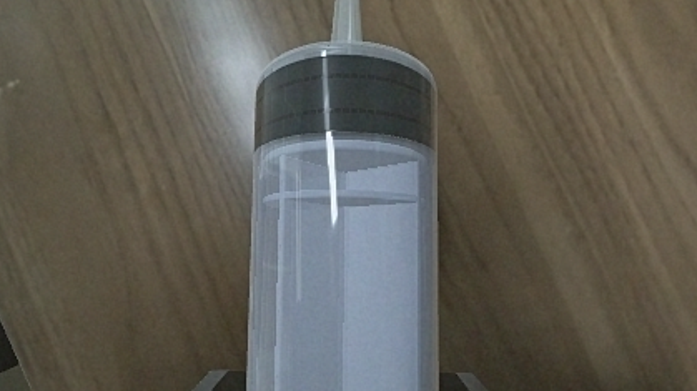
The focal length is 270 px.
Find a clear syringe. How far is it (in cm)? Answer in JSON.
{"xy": [303, 375], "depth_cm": 4.7}
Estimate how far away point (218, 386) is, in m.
0.068
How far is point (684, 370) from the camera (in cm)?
10.7
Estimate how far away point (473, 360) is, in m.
0.106
